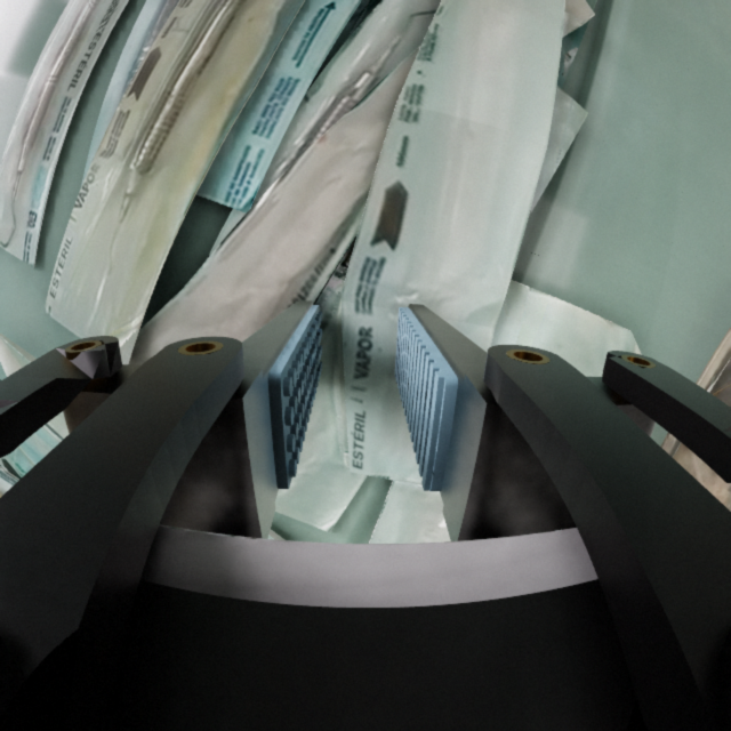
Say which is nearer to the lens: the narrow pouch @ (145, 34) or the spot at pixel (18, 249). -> the narrow pouch @ (145, 34)
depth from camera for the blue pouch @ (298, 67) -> 8.4 cm
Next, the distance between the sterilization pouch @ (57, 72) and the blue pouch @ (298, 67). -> 10.3 cm
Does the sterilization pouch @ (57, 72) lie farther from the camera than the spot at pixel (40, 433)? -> no
